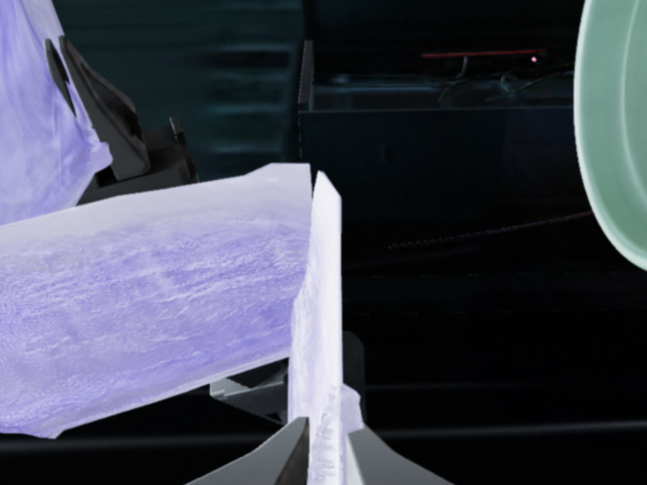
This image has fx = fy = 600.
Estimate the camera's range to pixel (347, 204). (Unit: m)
1.825 m.
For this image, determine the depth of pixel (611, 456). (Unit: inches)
58.6 in.
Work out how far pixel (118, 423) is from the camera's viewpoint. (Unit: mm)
1677 mm.
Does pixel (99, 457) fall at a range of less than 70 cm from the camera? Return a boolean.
False
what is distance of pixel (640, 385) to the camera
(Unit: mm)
1733 mm.
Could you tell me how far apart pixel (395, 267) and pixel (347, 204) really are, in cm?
25.2 cm.
